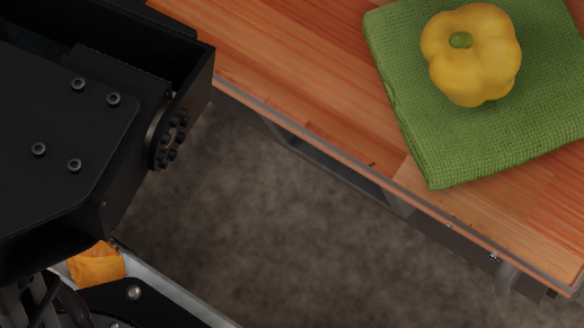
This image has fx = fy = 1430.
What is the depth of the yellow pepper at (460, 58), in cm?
69.2
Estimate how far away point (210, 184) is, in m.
1.33
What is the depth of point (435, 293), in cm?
126.2
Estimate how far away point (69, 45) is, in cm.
47.7
